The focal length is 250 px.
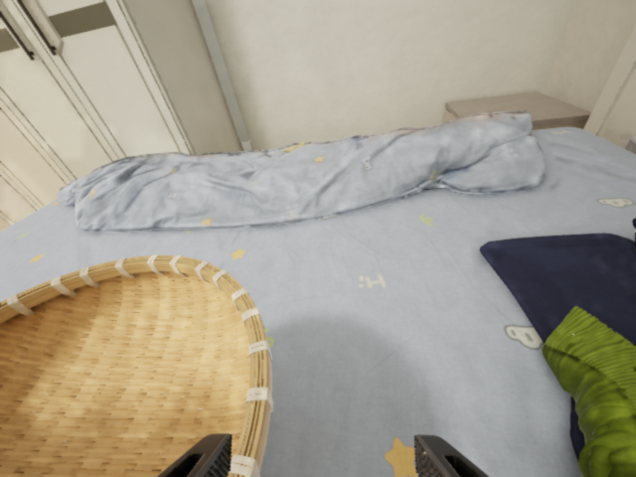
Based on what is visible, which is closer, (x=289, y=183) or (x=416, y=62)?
(x=289, y=183)

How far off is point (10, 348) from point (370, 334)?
39.1 cm

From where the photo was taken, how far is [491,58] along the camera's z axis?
3.844 feet

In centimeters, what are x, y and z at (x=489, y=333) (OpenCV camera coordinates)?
(24.4, 13.5, 35.4)

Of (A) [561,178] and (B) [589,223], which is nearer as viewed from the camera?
(B) [589,223]

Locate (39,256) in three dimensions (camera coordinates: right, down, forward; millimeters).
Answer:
(-778, 51, 695)

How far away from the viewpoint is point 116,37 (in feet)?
2.969

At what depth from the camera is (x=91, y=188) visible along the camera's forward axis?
894 mm

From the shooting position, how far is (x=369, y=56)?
1.232m

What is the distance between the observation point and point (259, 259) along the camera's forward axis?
1.797ft

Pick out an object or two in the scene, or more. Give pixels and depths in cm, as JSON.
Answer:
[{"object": "light blue patterned quilt", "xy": [294, 187], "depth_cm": 67.9}]

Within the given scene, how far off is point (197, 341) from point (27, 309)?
0.151 metres

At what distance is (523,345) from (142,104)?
1.431m

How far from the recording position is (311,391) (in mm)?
331

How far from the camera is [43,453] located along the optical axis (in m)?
0.189

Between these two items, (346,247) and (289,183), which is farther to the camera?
(289,183)

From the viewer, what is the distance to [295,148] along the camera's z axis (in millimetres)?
886

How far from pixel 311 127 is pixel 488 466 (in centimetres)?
154.4
